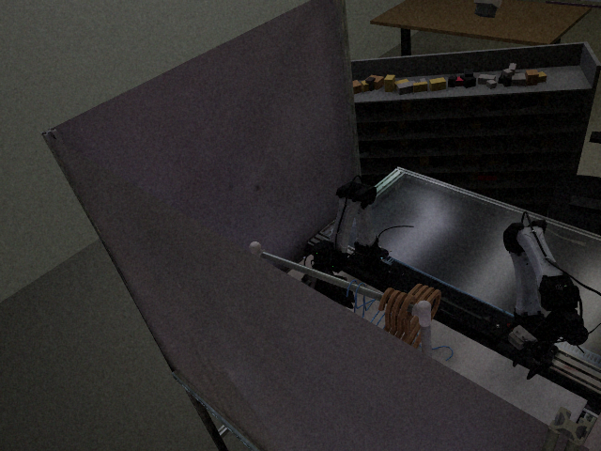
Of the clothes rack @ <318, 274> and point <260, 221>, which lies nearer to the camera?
clothes rack @ <318, 274>
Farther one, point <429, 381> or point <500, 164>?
point <500, 164>
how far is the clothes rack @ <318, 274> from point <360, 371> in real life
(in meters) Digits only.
0.53
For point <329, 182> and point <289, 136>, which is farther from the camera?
point <329, 182>
